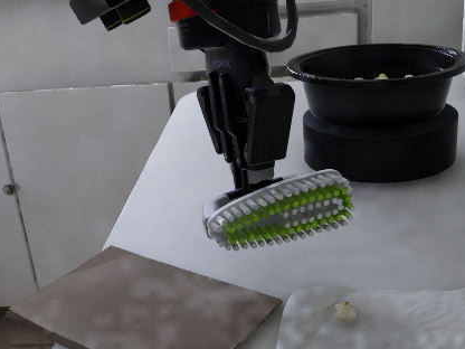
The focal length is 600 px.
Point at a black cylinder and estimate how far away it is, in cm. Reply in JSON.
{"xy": [385, 153], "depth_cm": 55.9}
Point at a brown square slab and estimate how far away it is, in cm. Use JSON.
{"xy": [189, 336], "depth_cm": 37.4}
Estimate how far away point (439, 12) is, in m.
1.296
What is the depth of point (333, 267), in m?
0.440
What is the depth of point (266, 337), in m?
0.372
